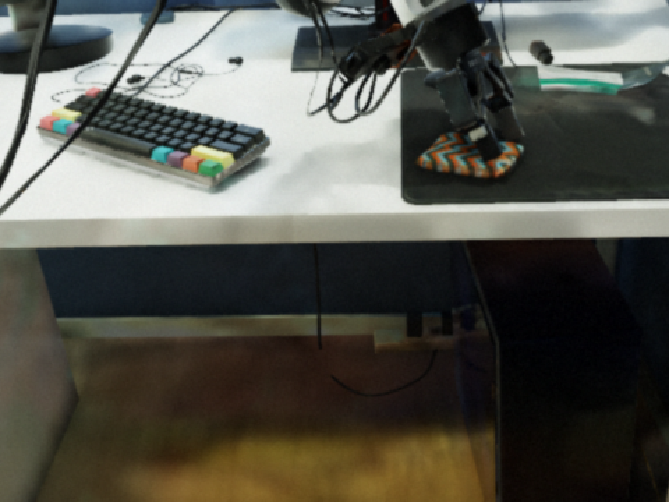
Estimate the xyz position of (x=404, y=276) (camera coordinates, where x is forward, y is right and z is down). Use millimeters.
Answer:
(1978, 148, 54)

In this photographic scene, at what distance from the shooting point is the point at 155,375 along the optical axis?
1971mm

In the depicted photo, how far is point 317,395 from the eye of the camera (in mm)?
1883

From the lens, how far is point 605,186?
100.7 centimetres

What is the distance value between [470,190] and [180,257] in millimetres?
1085

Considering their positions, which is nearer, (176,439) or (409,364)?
(176,439)

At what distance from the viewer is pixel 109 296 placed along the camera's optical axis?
2.054 m

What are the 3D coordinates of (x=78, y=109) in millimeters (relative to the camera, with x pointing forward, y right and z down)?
(1194, -320, -177)

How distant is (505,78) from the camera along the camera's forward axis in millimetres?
1097

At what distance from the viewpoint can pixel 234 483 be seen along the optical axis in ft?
5.541

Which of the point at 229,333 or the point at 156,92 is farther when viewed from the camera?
the point at 229,333

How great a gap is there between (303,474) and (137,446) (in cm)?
32.9

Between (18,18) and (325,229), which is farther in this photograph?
(18,18)

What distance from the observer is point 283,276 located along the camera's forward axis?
1998 mm

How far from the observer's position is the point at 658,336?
173.7cm

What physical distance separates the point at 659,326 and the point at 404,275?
528 millimetres

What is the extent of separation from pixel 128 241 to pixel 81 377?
103.5 centimetres
